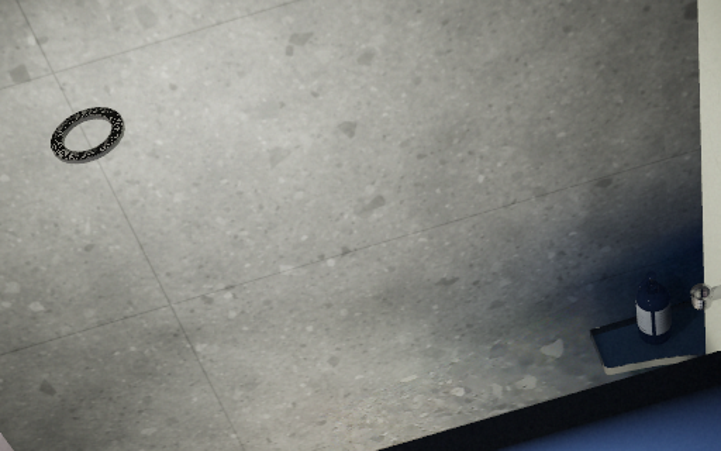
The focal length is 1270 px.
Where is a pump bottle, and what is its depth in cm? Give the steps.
Location: (661, 312)
Opposite edges: (636, 315), (671, 312)
Size in pixels = √((671 - 636)² + (315 - 312)²) = 35 px
Actual size ≈ 7.2 cm
Distance from the camera = focal length × actual size / size in pixels = 1270 × 7.2 / 35 = 261.3 cm
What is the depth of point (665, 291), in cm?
267.1
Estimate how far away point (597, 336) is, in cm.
280.3
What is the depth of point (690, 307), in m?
2.802
